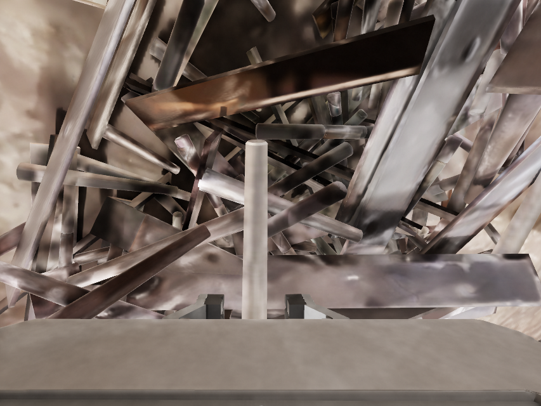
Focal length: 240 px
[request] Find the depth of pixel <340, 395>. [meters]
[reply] 0.065 m.
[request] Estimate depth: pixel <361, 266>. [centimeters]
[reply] 22.6 cm.
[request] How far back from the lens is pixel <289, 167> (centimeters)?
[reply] 25.8 cm.
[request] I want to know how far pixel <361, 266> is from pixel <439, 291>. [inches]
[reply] 2.7 in.
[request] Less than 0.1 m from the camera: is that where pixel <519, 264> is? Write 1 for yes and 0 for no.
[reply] 0
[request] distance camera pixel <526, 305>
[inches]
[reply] 9.0 in.
